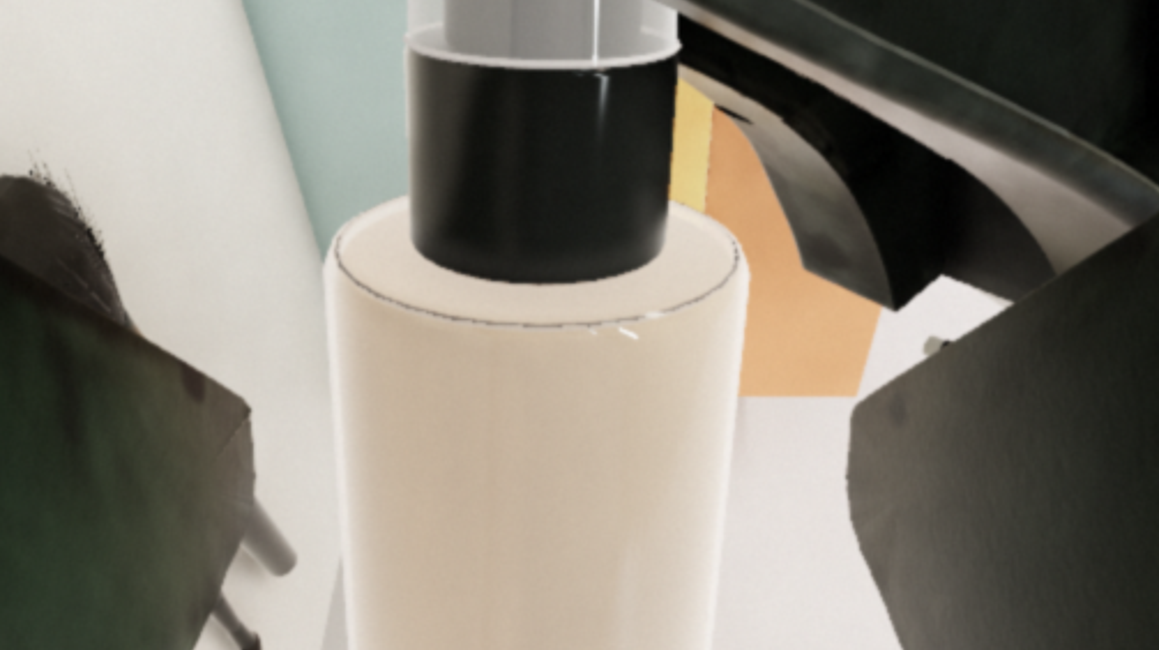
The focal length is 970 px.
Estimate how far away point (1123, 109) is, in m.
0.106
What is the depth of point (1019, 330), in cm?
6.5
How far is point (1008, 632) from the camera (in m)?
0.067
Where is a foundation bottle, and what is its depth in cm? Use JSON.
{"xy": [616, 374], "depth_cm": 7.1}
